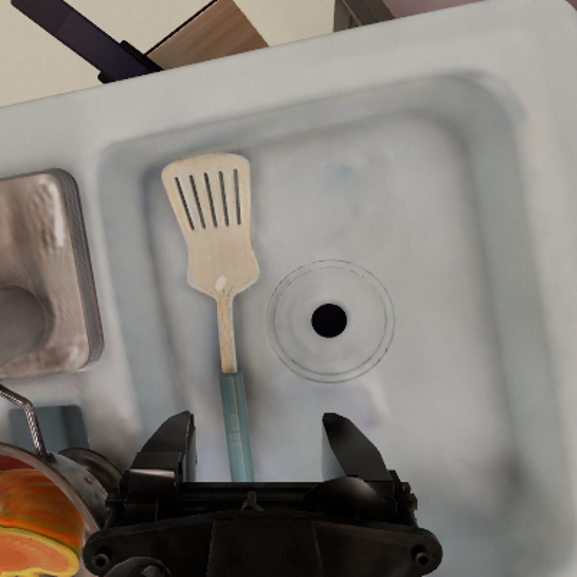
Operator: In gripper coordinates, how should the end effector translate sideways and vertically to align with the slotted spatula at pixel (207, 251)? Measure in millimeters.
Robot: 27 left / 72 up
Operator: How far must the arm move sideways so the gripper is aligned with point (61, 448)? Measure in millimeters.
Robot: 100 left
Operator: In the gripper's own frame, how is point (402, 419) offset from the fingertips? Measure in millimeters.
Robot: 74 right / 13 down / 46 forward
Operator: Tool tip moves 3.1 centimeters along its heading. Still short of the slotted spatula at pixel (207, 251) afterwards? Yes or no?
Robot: yes
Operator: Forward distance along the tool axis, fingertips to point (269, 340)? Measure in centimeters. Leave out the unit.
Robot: 5.7
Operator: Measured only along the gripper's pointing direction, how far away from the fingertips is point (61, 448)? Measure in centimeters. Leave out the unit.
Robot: 4.1
